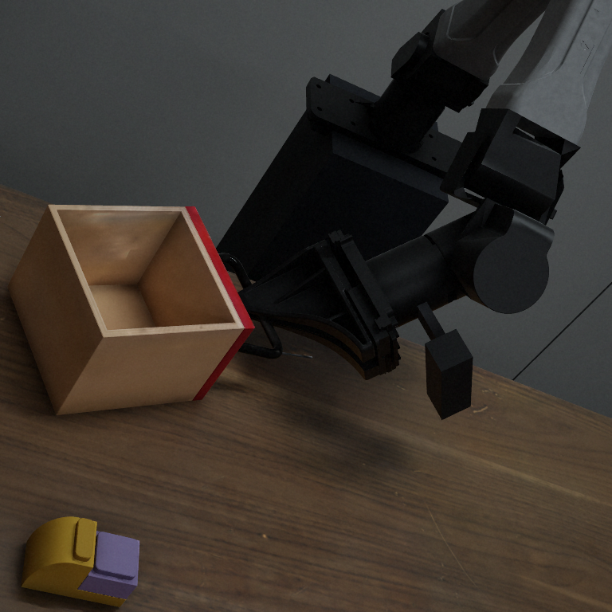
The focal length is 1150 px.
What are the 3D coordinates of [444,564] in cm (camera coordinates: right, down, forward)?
(10.5, 19.6, 87.6)

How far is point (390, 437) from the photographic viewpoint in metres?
0.937

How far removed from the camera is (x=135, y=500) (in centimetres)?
77.5

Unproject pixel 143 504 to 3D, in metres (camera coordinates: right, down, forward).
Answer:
(-0.109, 0.133, 0.777)

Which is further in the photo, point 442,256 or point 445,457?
point 445,457

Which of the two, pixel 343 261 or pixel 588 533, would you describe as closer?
pixel 343 261

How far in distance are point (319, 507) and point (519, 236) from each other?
245 millimetres

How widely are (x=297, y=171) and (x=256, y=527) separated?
535 mm

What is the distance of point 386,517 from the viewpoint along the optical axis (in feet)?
2.881

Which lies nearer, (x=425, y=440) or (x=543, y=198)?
(x=543, y=198)

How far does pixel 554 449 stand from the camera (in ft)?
3.388

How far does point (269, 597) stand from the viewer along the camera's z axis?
778 mm

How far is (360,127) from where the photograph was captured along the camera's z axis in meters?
1.206

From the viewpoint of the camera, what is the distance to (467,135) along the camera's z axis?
0.897 m

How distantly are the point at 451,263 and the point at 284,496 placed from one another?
21.4 centimetres

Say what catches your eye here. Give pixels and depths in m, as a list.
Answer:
- purple toy brick (120, 561): 0.699 m

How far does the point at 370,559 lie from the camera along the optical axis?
0.844 metres

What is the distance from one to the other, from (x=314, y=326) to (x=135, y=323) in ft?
0.443
